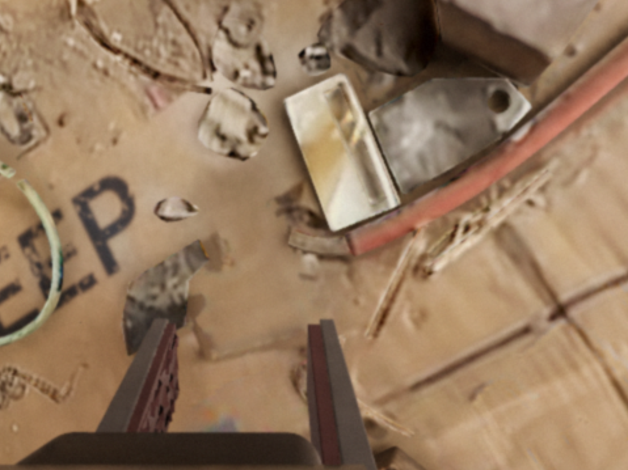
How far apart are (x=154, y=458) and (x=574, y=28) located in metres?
0.11

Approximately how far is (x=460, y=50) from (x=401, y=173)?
0.04 metres

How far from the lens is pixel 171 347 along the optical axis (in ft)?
0.47

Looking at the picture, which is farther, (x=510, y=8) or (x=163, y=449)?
(x=510, y=8)

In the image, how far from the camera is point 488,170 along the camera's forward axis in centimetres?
17.1

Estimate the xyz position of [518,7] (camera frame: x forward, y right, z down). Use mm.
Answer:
(120, 41, -46)

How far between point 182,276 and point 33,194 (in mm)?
63

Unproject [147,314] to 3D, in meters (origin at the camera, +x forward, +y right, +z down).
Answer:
(0.207, -0.058, 0.027)

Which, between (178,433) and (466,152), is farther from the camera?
(466,152)

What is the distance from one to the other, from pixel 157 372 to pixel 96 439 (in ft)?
0.27

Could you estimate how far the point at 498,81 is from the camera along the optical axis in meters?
0.17

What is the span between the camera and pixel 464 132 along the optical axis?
0.17 m

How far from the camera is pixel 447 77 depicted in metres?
0.17

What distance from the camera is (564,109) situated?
0.16 meters

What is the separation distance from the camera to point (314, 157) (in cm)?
18.1

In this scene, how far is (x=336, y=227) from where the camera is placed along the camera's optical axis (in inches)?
7.17
